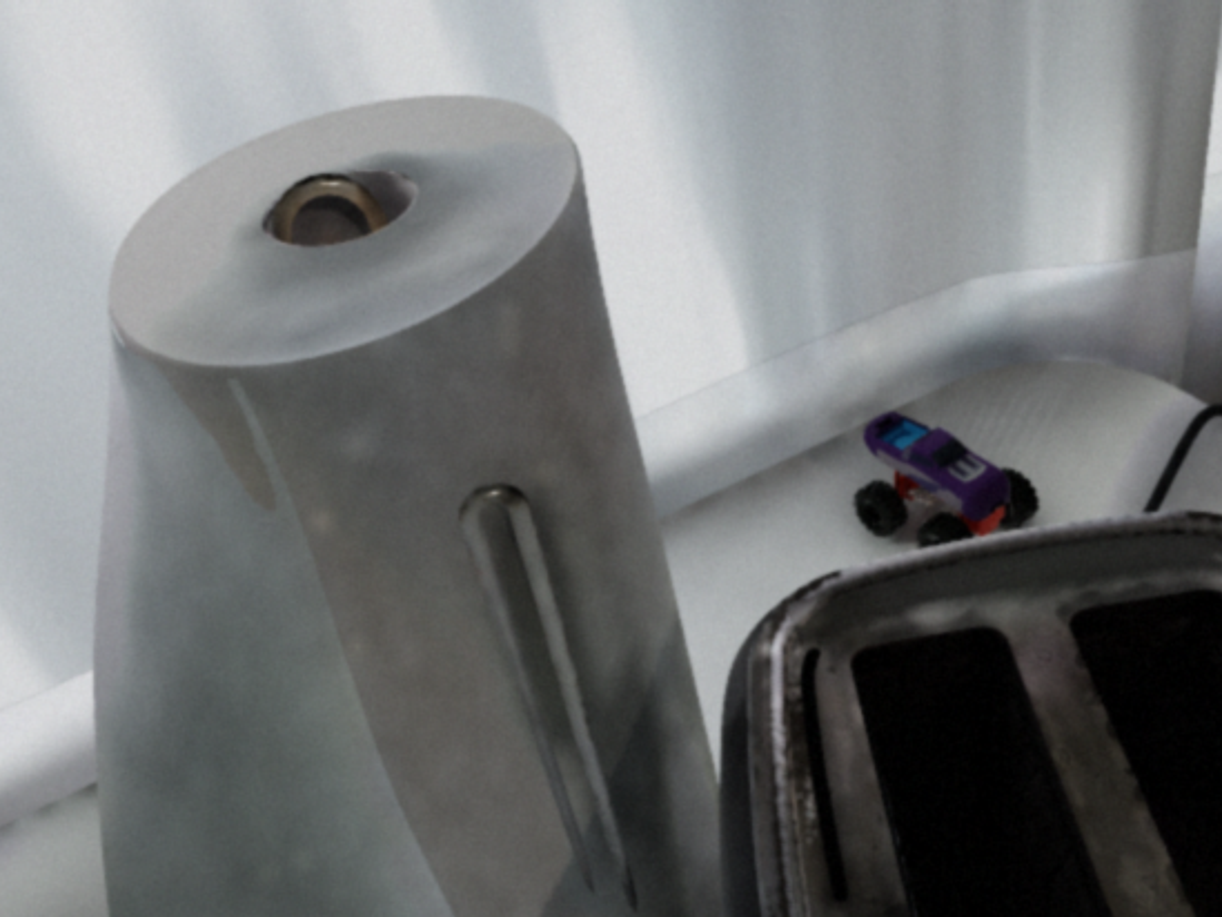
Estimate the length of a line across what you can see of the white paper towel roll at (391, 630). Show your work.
Actual span ≈ 16.4 cm
Edges: (93, 679), (672, 585)
Span in the image = √((672 - 93)² + (679 - 585)²) = 587 px
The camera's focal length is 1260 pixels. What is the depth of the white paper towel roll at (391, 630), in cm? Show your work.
Depth = focal length · actual span / span in the image = 1260 · 16.4 / 587 = 35.2 cm
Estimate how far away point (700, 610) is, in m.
0.583
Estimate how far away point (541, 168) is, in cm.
28.8
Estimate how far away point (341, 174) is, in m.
0.303
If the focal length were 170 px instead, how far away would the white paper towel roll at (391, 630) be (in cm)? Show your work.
Depth = focal length · actual span / span in the image = 170 · 16.4 / 587 = 4.7 cm
